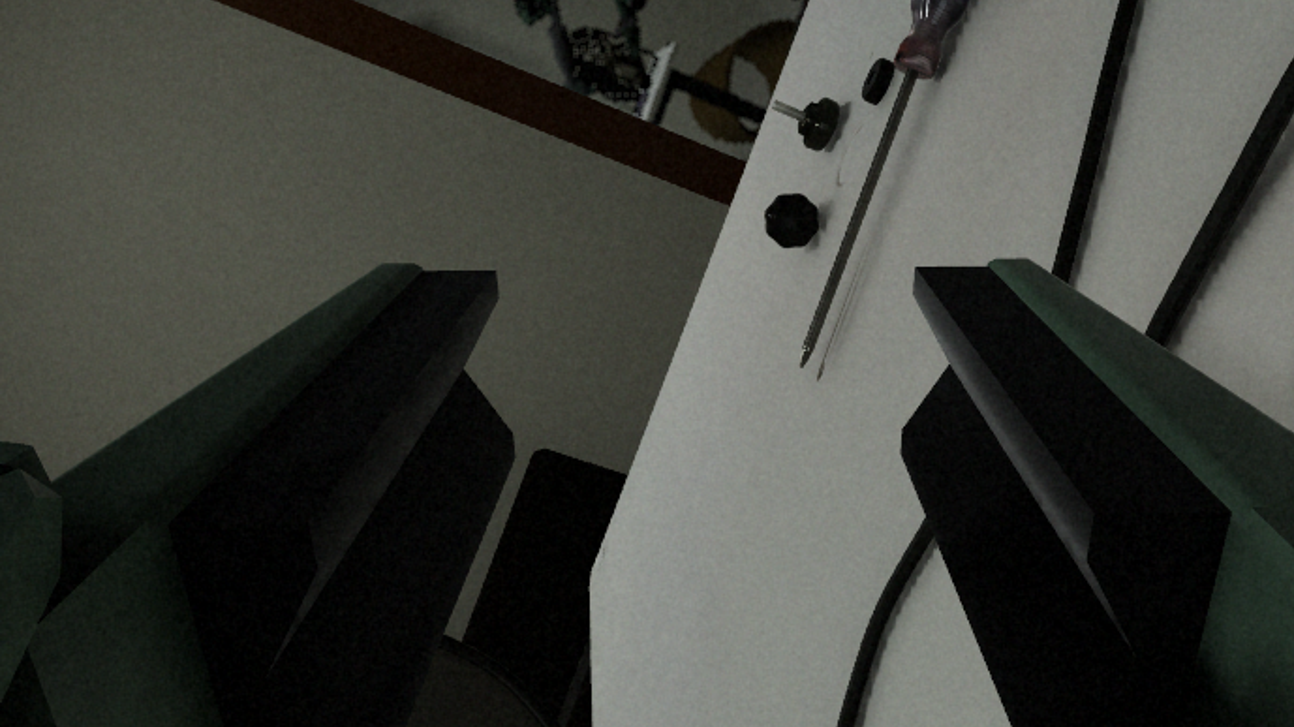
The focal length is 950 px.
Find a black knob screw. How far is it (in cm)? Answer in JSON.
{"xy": [797, 230], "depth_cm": 45.8}
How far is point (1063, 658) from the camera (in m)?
0.063
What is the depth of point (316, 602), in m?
0.063
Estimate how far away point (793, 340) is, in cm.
44.2
